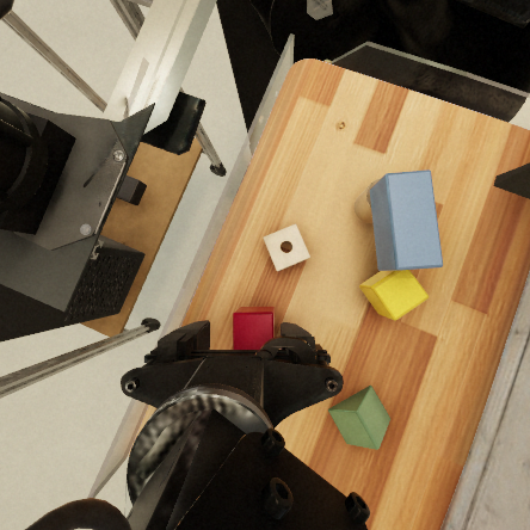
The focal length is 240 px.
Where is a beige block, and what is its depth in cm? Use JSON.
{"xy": [295, 256], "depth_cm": 18.6}
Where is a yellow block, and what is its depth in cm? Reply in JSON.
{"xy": [390, 295], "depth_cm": 16.4}
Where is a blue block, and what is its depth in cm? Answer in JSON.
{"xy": [396, 244], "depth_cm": 13.9}
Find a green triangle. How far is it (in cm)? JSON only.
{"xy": [363, 420], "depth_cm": 16.7}
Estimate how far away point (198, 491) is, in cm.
4.1
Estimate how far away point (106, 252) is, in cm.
45.5
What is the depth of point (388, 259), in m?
0.148
